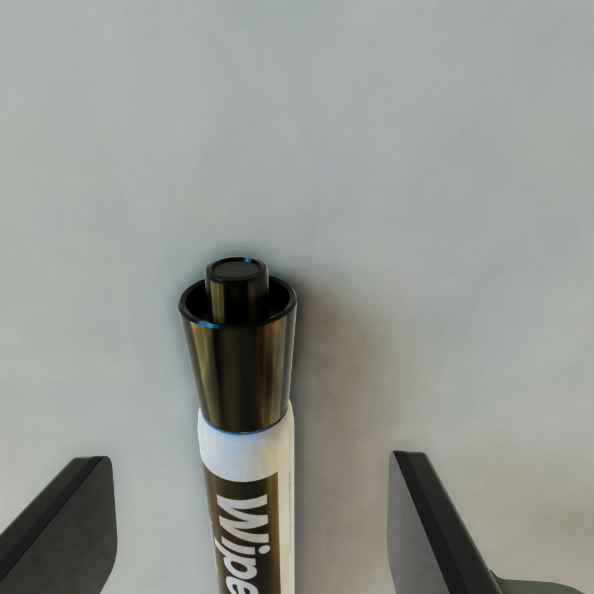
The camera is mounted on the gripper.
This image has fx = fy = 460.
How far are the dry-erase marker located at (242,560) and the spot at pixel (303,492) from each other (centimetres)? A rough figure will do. 2 centimetres or so.
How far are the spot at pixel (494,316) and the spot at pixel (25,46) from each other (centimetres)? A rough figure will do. 9 centimetres or so.
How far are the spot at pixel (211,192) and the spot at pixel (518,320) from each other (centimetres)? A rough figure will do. 6 centimetres or so.
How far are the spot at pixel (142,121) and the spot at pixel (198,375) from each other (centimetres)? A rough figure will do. 4 centimetres or so.
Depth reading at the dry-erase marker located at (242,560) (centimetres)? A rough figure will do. That's 9 centimetres.
